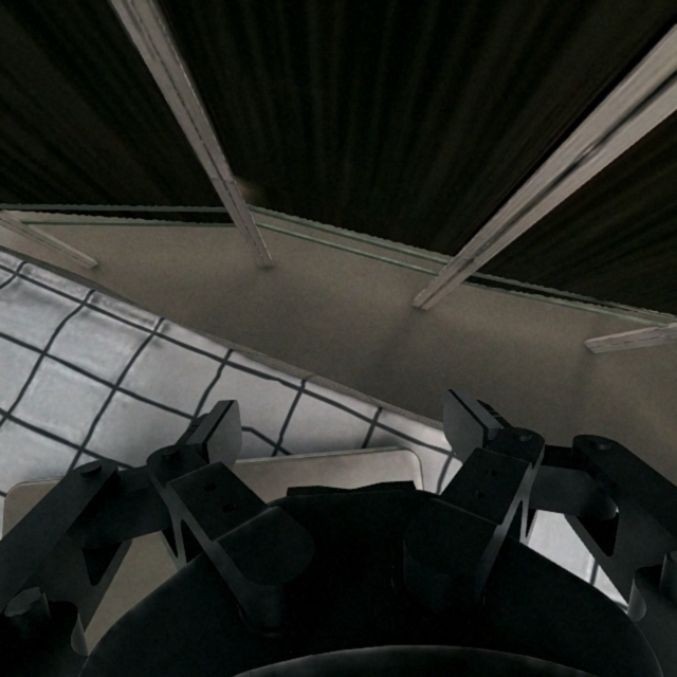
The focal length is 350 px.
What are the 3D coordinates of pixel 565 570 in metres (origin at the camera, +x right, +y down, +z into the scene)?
(0.039, 0.040, 0.060)

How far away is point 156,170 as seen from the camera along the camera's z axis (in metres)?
0.56

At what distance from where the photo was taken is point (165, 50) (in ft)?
1.16

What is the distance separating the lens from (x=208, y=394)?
0.664ft

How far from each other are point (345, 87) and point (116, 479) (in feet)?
1.28

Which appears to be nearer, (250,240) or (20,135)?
(20,135)

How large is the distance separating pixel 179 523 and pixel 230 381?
0.13 meters

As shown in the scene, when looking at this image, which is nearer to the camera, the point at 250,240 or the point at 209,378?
the point at 209,378

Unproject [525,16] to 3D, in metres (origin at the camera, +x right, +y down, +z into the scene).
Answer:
(0.133, -0.230, 0.249)

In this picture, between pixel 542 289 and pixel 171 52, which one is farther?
pixel 542 289

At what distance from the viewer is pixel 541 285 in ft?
2.17

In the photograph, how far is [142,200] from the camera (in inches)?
25.45

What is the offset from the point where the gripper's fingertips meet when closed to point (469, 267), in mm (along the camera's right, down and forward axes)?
(237, -162, 488)

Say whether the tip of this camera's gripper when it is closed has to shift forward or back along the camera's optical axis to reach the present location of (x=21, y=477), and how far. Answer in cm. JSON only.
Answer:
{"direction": "forward", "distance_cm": 3.7}

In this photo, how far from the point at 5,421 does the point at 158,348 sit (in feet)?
0.29

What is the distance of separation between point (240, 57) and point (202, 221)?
420mm

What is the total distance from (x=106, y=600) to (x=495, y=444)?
20.0 centimetres

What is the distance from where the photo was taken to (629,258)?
0.51 m

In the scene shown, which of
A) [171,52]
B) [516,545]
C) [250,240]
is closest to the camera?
[516,545]

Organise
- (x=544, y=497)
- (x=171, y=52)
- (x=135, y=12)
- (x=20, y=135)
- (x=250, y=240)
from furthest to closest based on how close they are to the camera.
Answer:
1. (x=250, y=240)
2. (x=20, y=135)
3. (x=171, y=52)
4. (x=135, y=12)
5. (x=544, y=497)

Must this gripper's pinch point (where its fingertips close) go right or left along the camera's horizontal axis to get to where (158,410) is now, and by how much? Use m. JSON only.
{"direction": "left", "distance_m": 0.104}

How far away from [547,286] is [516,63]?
18.48 inches

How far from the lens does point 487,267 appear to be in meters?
0.64

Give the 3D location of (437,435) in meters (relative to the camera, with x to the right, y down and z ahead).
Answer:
(0.057, 0.056, 0.203)

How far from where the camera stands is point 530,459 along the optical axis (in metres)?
0.09

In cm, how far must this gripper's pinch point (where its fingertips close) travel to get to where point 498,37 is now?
31.1

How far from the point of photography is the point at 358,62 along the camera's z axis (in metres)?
0.32
